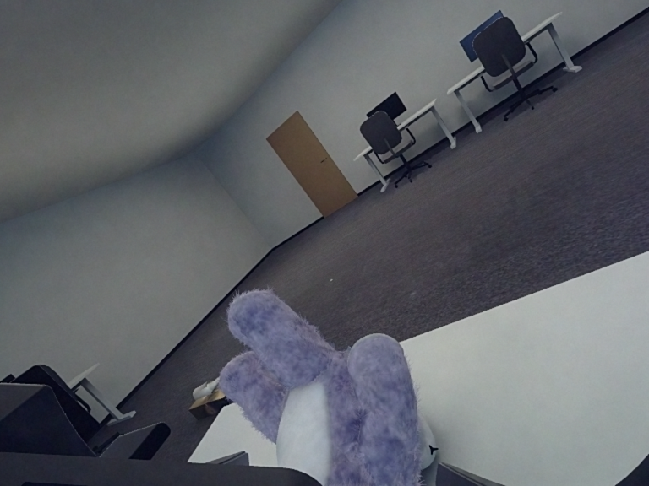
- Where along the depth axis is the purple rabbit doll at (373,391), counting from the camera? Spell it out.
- Two hundred nineteen millimetres.
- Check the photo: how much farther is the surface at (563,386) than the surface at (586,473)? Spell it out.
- Fifty-five millimetres.
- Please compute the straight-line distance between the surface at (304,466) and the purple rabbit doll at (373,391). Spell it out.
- Sixty-six millimetres.
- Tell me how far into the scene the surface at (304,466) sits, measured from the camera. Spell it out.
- Two hundred twenty-three millimetres.
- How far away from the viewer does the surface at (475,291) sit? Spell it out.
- One thousand eight hundred thirty-three millimetres.
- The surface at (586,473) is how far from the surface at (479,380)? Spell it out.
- One hundred twelve millimetres.
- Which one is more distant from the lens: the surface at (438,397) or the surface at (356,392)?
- The surface at (438,397).
